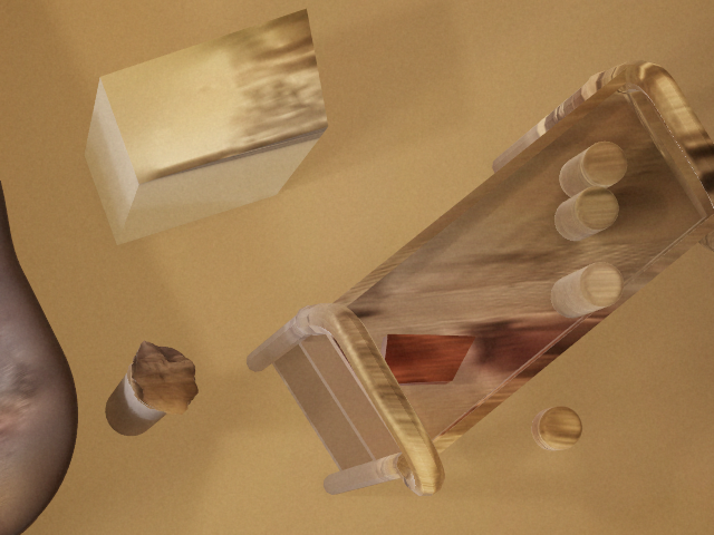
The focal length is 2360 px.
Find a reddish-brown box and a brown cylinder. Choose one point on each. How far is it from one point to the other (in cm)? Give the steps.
Reddish-brown box: pixel (427, 349), depth ≈ 298.4 cm
Brown cylinder: pixel (166, 372), depth ≈ 300.6 cm
Difference across the image ≈ 33.3 cm
Depth difference = 300.6 − 298.4 = 2.2 cm
Straight-line distance = √(difference across the image² + depth difference²) = √(33.3² + 2.2²) = 33.4 cm
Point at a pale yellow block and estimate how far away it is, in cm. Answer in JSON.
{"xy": [215, 103], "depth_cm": 314.7}
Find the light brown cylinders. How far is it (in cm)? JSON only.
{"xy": [588, 207], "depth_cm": 296.3}
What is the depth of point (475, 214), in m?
3.081
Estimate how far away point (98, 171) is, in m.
3.590
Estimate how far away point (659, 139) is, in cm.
309.9
